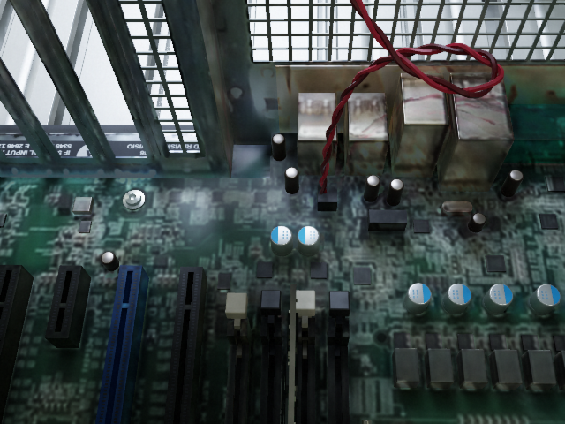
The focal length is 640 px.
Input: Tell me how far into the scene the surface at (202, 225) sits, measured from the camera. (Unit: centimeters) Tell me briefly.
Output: 23.0cm from the camera.
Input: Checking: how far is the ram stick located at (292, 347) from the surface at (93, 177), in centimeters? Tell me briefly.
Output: About 12.4cm.
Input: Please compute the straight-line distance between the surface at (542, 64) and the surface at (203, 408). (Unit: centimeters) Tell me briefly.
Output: ~15.9cm
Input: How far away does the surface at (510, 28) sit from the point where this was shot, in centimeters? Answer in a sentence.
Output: That's 29.6cm.
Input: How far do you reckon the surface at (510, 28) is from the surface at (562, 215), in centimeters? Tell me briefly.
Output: About 11.1cm.
